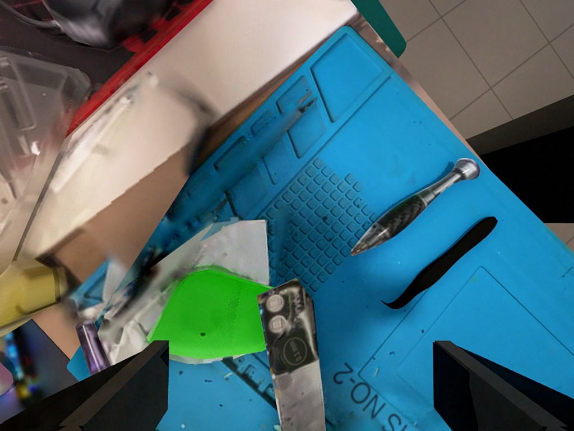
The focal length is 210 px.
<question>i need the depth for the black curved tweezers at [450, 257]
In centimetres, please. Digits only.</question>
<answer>15.1</answer>
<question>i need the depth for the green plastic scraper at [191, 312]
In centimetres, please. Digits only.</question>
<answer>13.2</answer>
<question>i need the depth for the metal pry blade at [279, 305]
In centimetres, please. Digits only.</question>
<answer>13.7</answer>
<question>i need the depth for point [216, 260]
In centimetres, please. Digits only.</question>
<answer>13.9</answer>
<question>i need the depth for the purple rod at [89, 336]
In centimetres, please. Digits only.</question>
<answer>12.8</answer>
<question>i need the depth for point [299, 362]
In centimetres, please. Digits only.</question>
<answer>13.9</answer>
